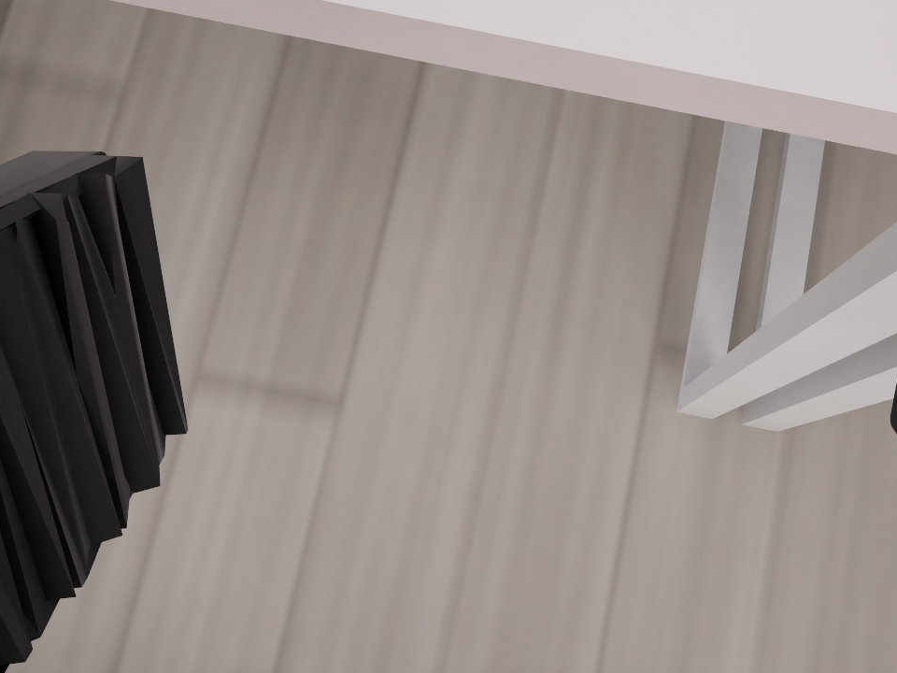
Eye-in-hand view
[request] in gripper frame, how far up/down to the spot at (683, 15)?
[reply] up: 1.3 centimetres
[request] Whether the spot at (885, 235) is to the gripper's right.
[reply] yes
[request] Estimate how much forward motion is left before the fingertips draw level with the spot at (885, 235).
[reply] 28.5 centimetres
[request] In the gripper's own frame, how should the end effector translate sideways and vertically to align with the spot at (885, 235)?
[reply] right: 14.8 centimetres, down: 9.0 centimetres
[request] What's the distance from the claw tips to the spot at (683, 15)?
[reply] 15.9 centimetres
